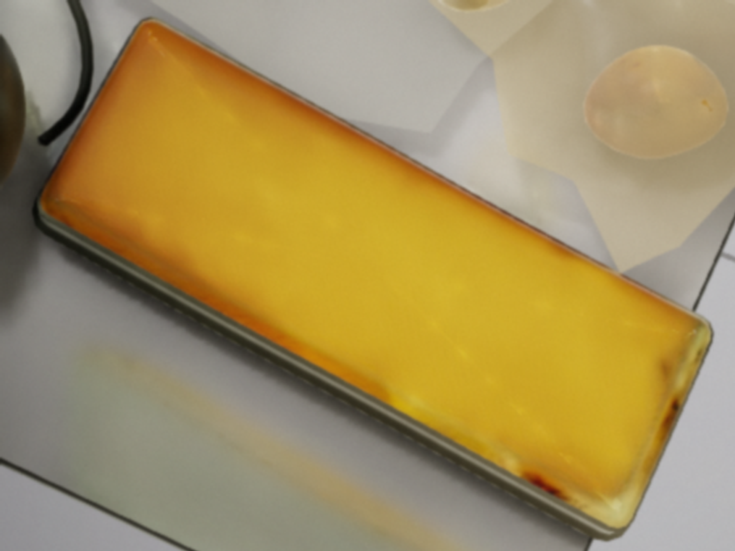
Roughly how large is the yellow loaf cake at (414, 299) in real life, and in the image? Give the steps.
Actual size ≈ 30.0 cm
Edge pixels: (82, 117), (670, 440)
Size in pixels = √((670 - 82)² + (440 - 117)²) = 671 px
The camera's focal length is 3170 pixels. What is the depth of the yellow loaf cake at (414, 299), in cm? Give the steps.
Distance = focal length × actual size / size in pixels = 3170 × 30.0 / 671 = 141.7 cm
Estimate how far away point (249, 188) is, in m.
1.417
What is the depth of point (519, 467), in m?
1.414
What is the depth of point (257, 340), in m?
1.425
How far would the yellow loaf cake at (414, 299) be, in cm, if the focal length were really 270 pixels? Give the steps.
Distance = focal length × actual size / size in pixels = 270 × 30.0 / 671 = 12.1 cm
